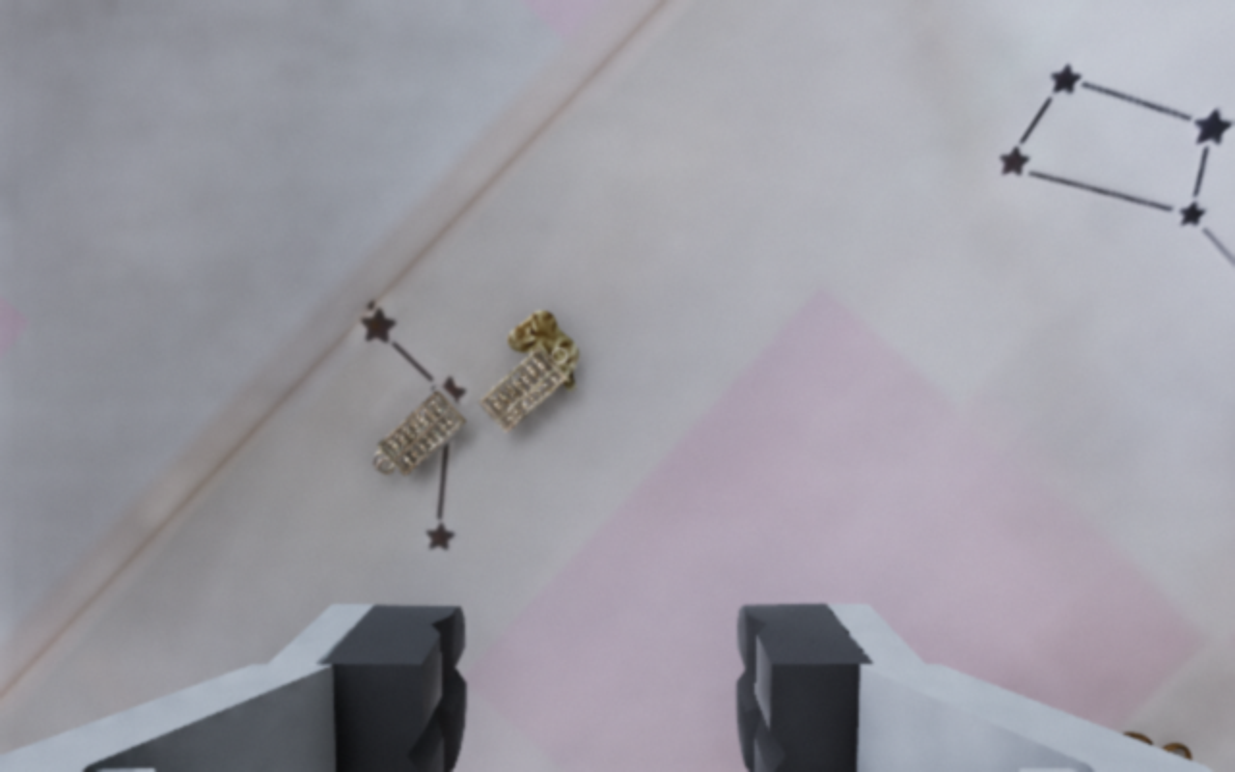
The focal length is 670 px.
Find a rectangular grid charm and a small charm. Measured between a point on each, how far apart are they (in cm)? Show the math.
Rectangular grid charm: pixel (408, 419), depth ≈ 12.3 cm
Small charm: pixel (539, 327), depth ≈ 12.2 cm
Offset across the image ≈ 3.0 cm
Depth offset = 12.3 - 12.2 = 0.1 cm
Distance = √(offset across the image² + depth offset²) = √(3.0² + 0.1²) = 3.0 cm
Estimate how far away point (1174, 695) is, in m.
0.128
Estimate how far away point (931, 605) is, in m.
0.127
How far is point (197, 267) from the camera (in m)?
0.124
